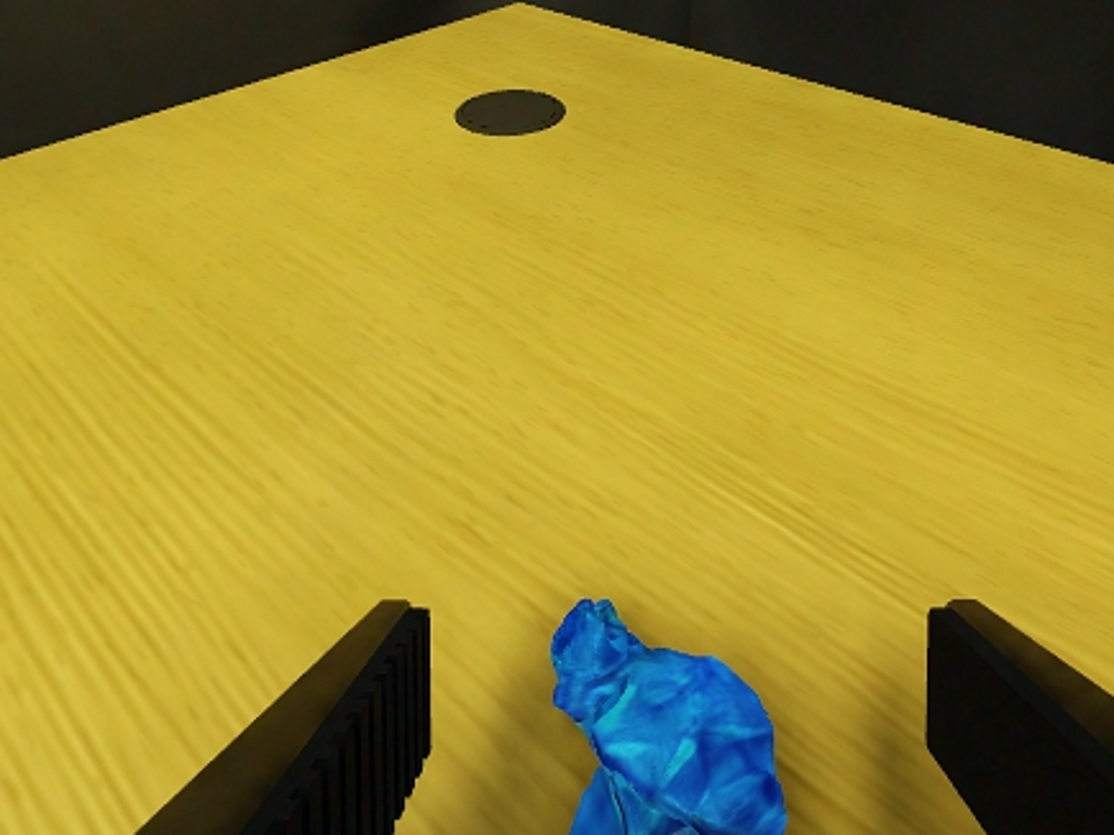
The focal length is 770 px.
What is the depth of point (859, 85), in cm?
75.5
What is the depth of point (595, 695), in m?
0.142
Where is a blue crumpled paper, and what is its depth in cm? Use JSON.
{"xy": [656, 785], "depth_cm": 13.5}
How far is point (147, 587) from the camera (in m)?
0.188
